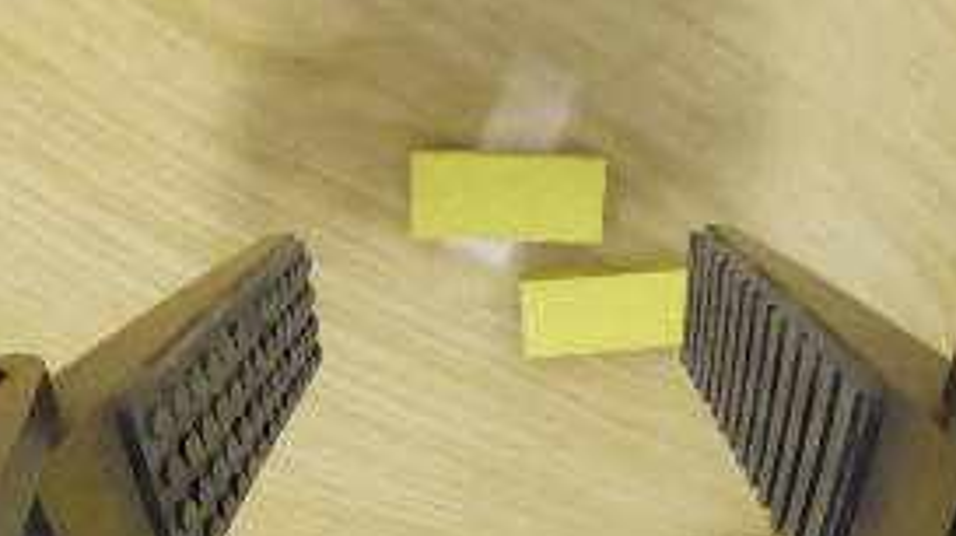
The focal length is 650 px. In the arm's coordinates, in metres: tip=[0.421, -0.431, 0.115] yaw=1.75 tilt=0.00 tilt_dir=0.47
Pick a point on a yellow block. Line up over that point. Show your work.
Yellow block: pixel (523, 201)
Where the gripper would land: (500, 221)
Error right in the image ≈ 0.005 m
Error up in the image ≈ 0.005 m
Image right, in the arm's axes = (cos(yaw), sin(yaw)) = (cos(1.75), sin(1.75)) = (-0.178, 0.984)
Image up, in the arm's axes = (-sin(yaw), cos(yaw)) = (-0.984, -0.178)
Move = error right × image right + error up × image up = 0.005 × (-0.178, 0.984) + 0.005 × (-0.984, -0.178) = (-0.006, 0.004) m
Target = tip + move = (0.421, -0.431) + (-0.006, 0.004) = (0.415, -0.427) m
Distance to move = √((-0.006)² + 0.004²) = 0.007 m
Already lined up (within 0.02 m)? 0.007 < 0.02, so yes
